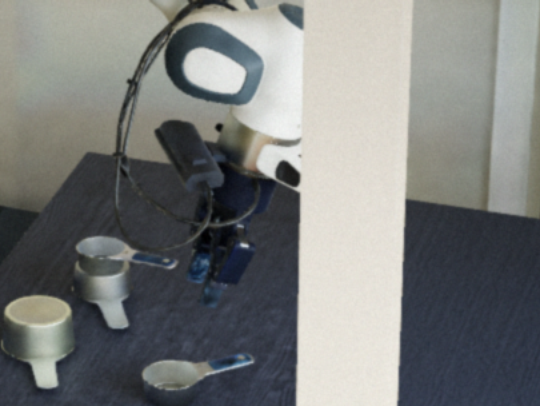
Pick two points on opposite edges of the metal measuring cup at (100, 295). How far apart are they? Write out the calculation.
Real size ~ 6.6 cm
Opposite edges: (75, 295), (129, 295)
Size in the image = 129 - 75 = 54 px
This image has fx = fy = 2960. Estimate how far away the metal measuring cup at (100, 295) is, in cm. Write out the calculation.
Distance = focal length * real size / size in the image = 2960 * 6.6 / 54 = 361.8 cm
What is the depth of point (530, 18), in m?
4.430
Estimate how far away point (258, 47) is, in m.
3.264
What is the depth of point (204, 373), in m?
3.399
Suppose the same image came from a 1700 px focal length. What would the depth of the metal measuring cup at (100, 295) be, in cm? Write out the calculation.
Distance = focal length * real size / size in the image = 1700 * 6.6 / 54 = 207.8 cm
